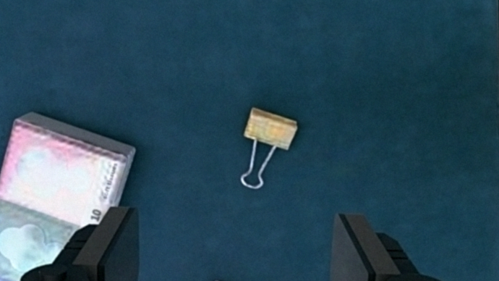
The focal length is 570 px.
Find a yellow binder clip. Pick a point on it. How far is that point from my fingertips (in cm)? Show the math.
Where the fingertips would meet: pixel (235, 249), depth ≈ 15.0 cm
Yellow binder clip: pixel (262, 130), depth ≈ 39.2 cm
Forward = object depth − fingertip depth = 39.2 − 15.0 = 24.2 cm
Right of the fingertips ≈ 2.0 cm
Down from the fingertips ≈ -3.4 cm
Total distance = √(forward² + right² + down²) = √(24.2² + 2.0² + (-3.4)²) = 24.5 cm
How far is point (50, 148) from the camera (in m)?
0.378
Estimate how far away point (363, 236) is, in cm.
13.3
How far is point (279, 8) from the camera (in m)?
0.384
